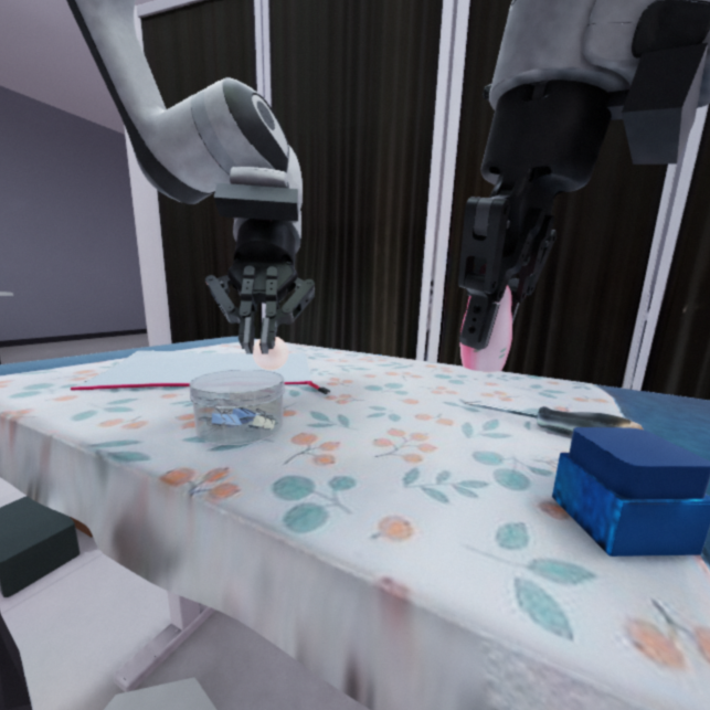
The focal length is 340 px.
Roughly how far is the clear round tub at (267,423) from the blue box at (602,468) in the actual scene?
A: 0.286 meters B: 0.546 meters
A: 0.286 meters

What's the depth of the black handled screwdriver at (599,420) in this frame?
A: 0.723 meters B: 0.348 meters C: 0.167 meters D: 1.504 meters
B: 0.348 meters

What's the camera depth reading for the clear round tub at (267,423)?
A: 0.196 meters B: 0.348 meters
B: 0.348 meters

How far from the surface at (356,243) is the black handled screwdriver at (599,420)?
A: 3.662 meters B: 0.830 meters C: 2.233 meters D: 1.361 meters
B: 0.830 meters

